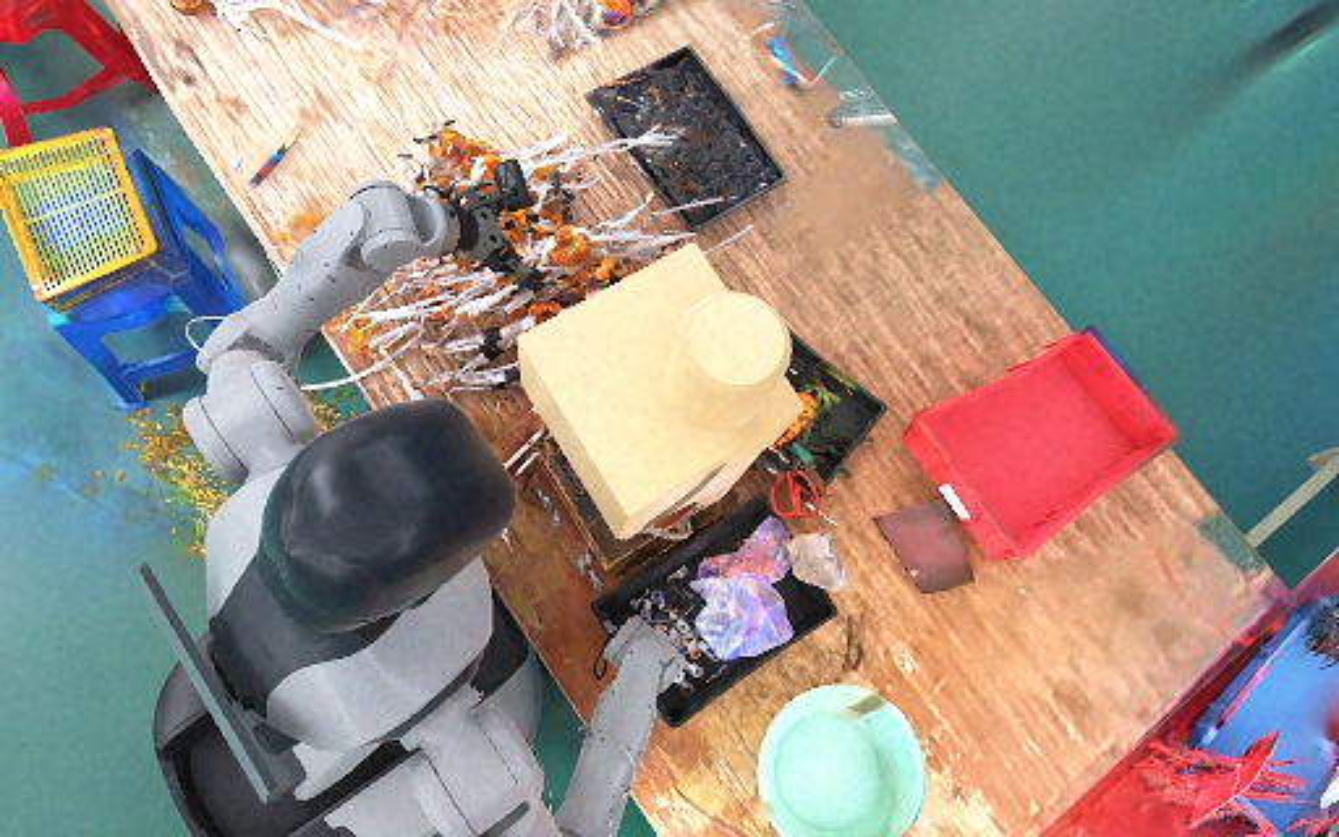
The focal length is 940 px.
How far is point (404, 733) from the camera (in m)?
1.020
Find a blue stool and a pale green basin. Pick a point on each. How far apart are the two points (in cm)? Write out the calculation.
Blue stool: at (186, 275), depth ≈ 197.4 cm
Pale green basin: at (840, 759), depth ≈ 161.8 cm
Gap across the image ≈ 157.4 cm
Depth gap = 197.4 - 161.8 = 35.6 cm
Straight-line distance = √(gap across the image² + depth gap²) = √(157.4² + 35.6²) = 161.4 cm
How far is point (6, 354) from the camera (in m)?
2.332
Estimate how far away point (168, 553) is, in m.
2.259
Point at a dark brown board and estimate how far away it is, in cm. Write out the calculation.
Position in the image: (942, 566)
Edge pixels: (907, 507), (942, 590)
Apparent size = √((942 - 907)² + (590 - 507)²) = 90 px
Real size ≈ 16.0 cm
Depth = focal length × real size / apparent size = 940 × 16.0 / 90 = 167.1 cm
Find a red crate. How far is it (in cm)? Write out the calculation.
Position in the image: (1078, 438)
Edge pixels: (948, 502), (1129, 366)
Apparent size = √((1129 - 948)² + (502 - 366)²) = 226 px
Real size ≈ 42.4 cm
Depth = focal length × real size / apparent size = 940 × 42.4 / 226 = 176.4 cm
